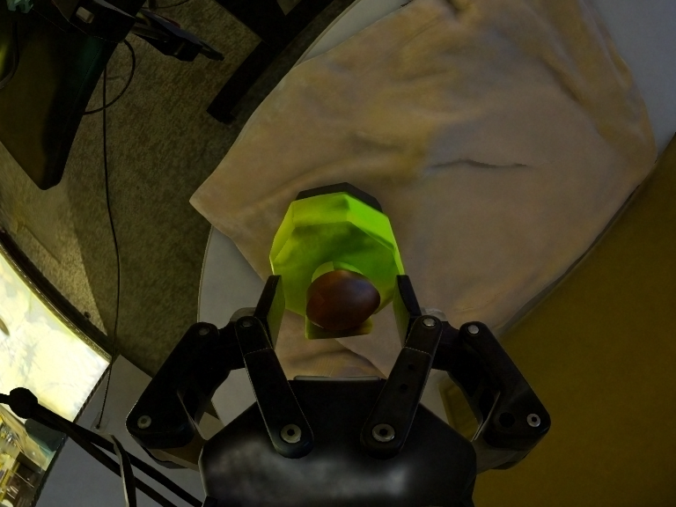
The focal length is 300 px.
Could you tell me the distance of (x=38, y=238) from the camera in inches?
39.50

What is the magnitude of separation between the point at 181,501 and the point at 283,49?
1986mm

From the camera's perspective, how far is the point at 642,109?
6.17 inches

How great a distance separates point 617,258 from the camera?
0.210 metres

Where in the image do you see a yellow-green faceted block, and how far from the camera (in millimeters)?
[341,233], 154 millimeters

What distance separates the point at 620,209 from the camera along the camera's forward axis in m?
0.224

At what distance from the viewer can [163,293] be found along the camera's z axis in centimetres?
113.5

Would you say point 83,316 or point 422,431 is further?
point 83,316

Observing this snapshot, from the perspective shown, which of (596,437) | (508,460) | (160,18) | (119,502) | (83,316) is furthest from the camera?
(83,316)

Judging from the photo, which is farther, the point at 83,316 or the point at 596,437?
the point at 83,316

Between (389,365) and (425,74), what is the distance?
0.265 meters

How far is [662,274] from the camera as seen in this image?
0.156 meters

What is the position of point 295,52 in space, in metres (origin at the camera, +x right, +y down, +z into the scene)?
(-0.126, -0.594, 0.743)

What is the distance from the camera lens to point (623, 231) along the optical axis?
0.701 feet

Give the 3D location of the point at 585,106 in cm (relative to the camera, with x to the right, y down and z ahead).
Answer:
(21.2, -12.6, 17.3)

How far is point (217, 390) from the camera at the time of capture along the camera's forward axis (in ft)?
1.112

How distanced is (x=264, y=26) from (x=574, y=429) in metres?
0.799

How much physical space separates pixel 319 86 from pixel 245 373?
0.999 ft
